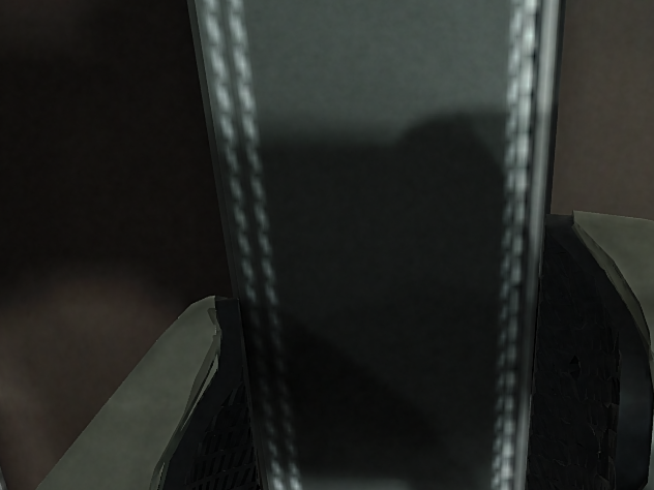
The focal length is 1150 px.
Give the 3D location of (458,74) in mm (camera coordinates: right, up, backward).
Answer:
(12, 16, -108)

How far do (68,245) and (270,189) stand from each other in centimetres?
5.7

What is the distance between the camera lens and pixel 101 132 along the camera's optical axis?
5.99 inches

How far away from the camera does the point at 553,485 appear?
113mm

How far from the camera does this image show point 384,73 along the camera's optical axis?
0.356 feet

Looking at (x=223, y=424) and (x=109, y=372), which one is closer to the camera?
(x=223, y=424)

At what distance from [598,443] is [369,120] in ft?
0.124

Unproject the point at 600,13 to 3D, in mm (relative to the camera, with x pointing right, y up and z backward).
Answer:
(33, 28, -138)

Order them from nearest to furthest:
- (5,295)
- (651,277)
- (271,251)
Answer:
1. (651,277)
2. (271,251)
3. (5,295)

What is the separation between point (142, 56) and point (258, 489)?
0.056 meters

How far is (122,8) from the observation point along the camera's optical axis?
0.140 meters

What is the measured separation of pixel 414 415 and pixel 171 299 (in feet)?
0.160

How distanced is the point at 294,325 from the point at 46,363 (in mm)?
66

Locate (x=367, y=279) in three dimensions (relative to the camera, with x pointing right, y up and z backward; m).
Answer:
(0.004, -0.004, -0.125)

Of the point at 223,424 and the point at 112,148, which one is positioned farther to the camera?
the point at 112,148

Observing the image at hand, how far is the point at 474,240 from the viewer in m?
0.121

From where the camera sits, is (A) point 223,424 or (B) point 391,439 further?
(B) point 391,439

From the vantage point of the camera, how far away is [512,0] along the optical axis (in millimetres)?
103

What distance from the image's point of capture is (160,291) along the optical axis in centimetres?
17.0

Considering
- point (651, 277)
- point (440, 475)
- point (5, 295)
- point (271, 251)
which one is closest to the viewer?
point (651, 277)

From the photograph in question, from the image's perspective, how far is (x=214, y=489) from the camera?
0.367 feet

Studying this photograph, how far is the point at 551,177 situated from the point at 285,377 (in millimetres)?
40

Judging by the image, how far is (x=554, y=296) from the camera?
0.101 m
